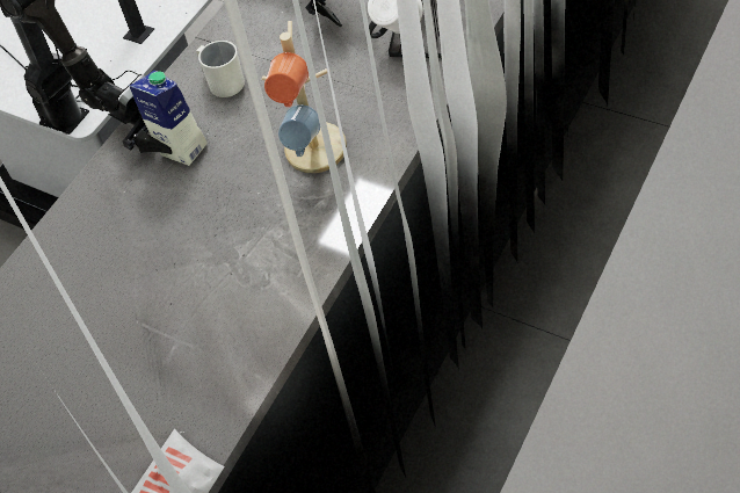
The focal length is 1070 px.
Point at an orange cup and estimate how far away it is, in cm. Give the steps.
Location: (281, 80)
Endpoints: (271, 99), (298, 55)
Apparent size = √((298 - 271)² + (99 - 55)²) = 52 px
Physical size ≈ 9.5 cm
Depth = focal length · physical size / apparent size = 1070 · 9.5 / 52 = 195.5 cm
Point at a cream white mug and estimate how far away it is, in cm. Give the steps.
Location: (226, 79)
Endpoints: (213, 41), (231, 96)
Apparent size = √((231 - 213)² + (96 - 41)²) = 58 px
Physical size ≈ 12.3 cm
Depth = focal length · physical size / apparent size = 1070 · 12.3 / 58 = 226.9 cm
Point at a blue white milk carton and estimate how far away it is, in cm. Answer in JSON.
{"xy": [161, 120], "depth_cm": 212.1}
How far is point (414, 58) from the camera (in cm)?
192.2
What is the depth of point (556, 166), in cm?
303.8
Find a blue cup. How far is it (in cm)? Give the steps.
Location: (297, 123)
Endpoints: (285, 147), (312, 107)
Apparent size = √((312 - 285)² + (147 - 107)²) = 48 px
Physical size ≈ 9.5 cm
Depth = focal length · physical size / apparent size = 1070 · 9.5 / 48 = 211.8 cm
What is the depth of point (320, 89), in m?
2.31
